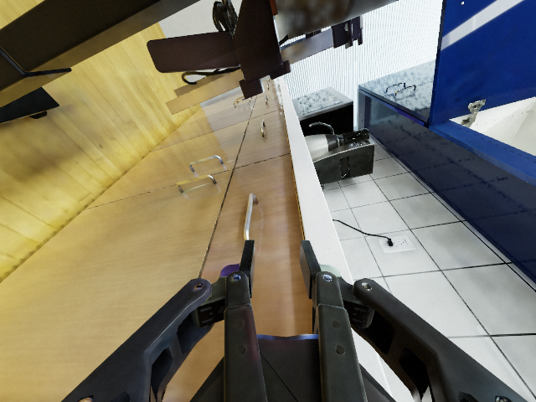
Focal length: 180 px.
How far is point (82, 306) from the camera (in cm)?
29.0
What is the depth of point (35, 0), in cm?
67.6
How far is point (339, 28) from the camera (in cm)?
18.4
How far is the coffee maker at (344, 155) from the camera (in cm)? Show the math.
True span ≈ 25.2 cm
Opposite edges: (339, 134), (350, 178)
Span in the image = √((350 - 339)² + (178 - 134)²) = 45 px
Distance = focal length · true span / span in the image = 180 · 25.2 / 45 = 100.8 cm
